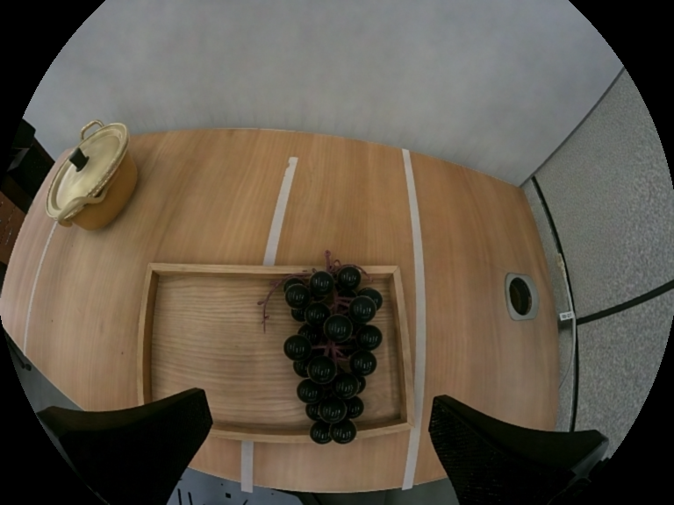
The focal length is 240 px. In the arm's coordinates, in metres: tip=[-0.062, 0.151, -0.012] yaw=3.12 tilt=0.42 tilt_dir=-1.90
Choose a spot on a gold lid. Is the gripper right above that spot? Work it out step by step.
Gold lid: pixel (93, 167)
Going straight down, the gripper lands at: (311, 389)
Error right in the image ≈ -0.295 m
Error up in the image ≈ 0.198 m
Image right, in the arm's axes = (cos(yaw), sin(yaw)) = (cos(3.12), sin(3.12)) = (-1.000, 0.022)
Image up, in the arm's axes = (-sin(yaw), cos(yaw)) = (-0.022, -1.000)
Move = error right · image right + error up · image up = -0.295 · (-1.000, 0.022) + 0.198 · (-0.022, -1.000) = (0.291, -0.204) m
Target = tip + move = (-0.062, 0.151) + (0.291, -0.204) = (0.229, -0.053) m
Length of the move = √(0.291² + (-0.204)²) = 0.355 m
Lined up (within 0.02 m)? 0.355 ≥ 0.02, so no
